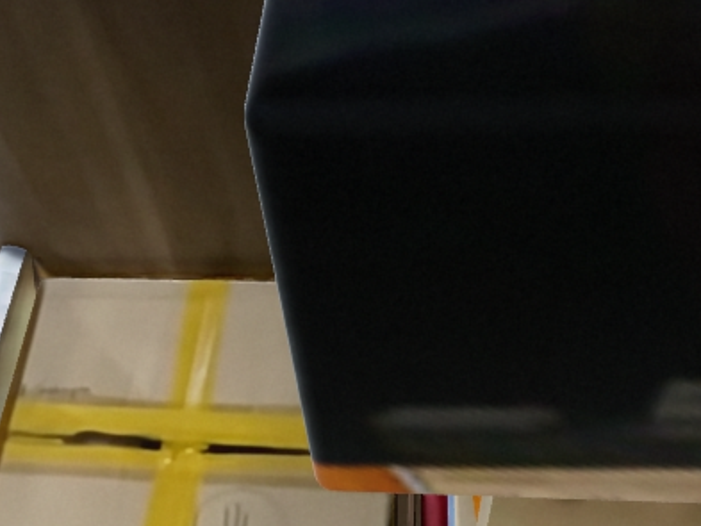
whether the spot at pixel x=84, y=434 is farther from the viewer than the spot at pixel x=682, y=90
Yes
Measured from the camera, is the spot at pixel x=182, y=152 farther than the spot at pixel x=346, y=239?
Yes
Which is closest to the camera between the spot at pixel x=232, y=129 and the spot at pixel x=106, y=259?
The spot at pixel x=232, y=129
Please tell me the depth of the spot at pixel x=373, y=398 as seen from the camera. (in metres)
0.198 m
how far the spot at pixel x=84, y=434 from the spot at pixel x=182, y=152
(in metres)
0.276 m
